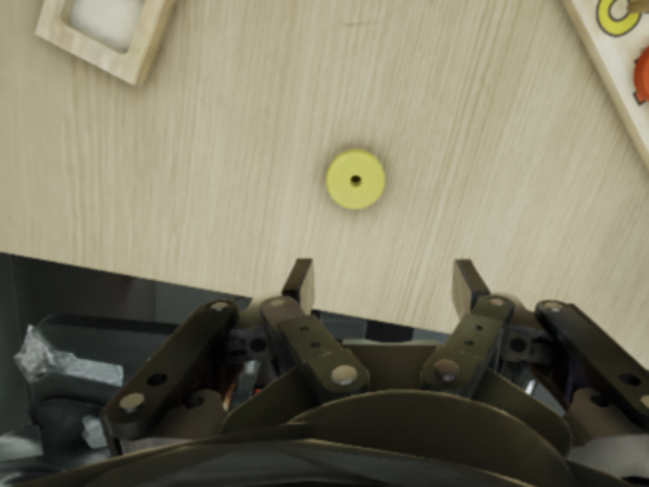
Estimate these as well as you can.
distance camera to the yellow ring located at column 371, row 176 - 0.276 metres.
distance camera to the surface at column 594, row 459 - 0.102 metres.
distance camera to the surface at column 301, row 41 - 0.261 metres.
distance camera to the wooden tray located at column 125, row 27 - 0.260 metres.
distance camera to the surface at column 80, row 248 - 0.317 metres.
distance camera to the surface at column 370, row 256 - 0.307 metres.
